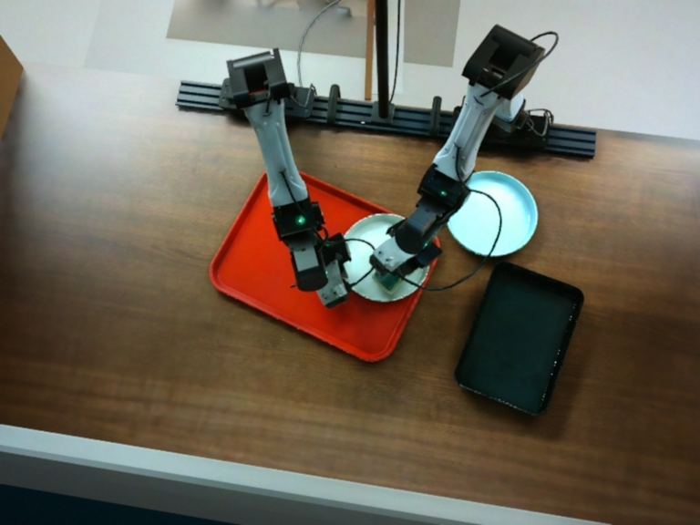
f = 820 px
Operator: Need depth of the black tray near [509, 363] from the camera.
A) 5 ft B) 1 ft C) 2 ft
Robot: A) 5 ft
Operator: I need to know if the spot at pixel [69, 337] is closer than 10 ft to the camera.
A) No B) Yes
Robot: B) Yes
Operator: I'd like the distance from the camera to the spot at pixel [446, 119].
A) 11 ft B) 3 ft C) 21 ft D) 6 ft
Robot: D) 6 ft
Operator: What distance is the spot at pixel [496, 172] from the camera at?
A) 5 ft B) 3 ft
Robot: A) 5 ft
Operator: does the camera sit more than 3.3 ft from the spot at pixel [655, 454]
A) Yes B) No
Robot: A) Yes
Operator: From this vantage point, how far off is the spot at pixel [333, 286]?
A) 23 ft B) 11 ft C) 5 ft
Robot: C) 5 ft
